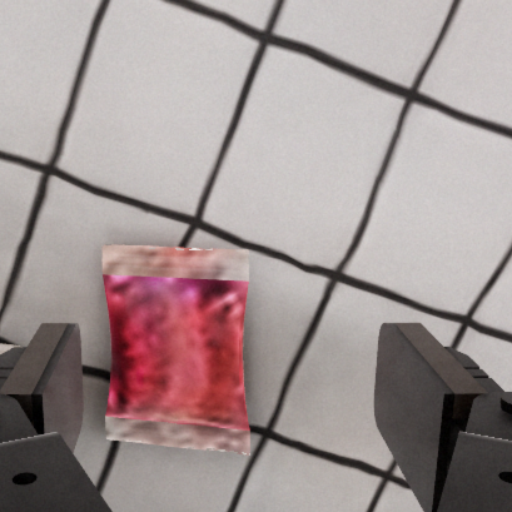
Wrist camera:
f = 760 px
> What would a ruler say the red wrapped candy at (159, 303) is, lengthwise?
Roughly 5.4 centimeters
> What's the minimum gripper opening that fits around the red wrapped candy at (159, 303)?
Roughly 3.2 centimeters
